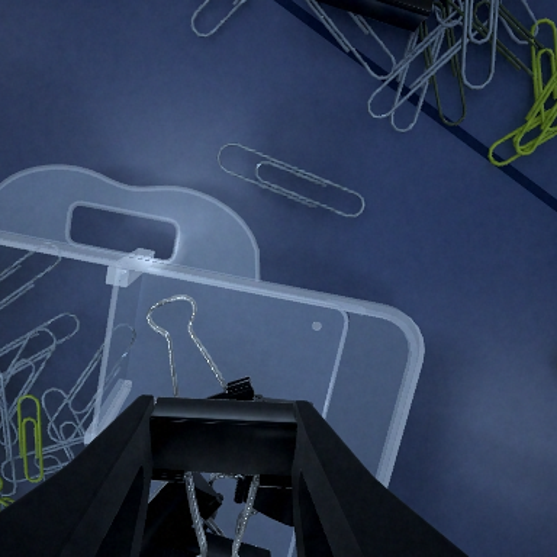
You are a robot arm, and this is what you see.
<question>hand lined up w/ the paper clips located at (3, 403) to within 0.04m? (Y/N)</question>
<answer>N</answer>
<question>For alignment with the yellow-green paper clip located at (38, 453), would you move the gripper left or right?</question>
<answer>left</answer>
<question>Give the up/down error between the gripper's forward axis and the yellow-green paper clip located at (38, 453), measured in the wrist camera view.</question>
<answer>down by 0.045m</answer>
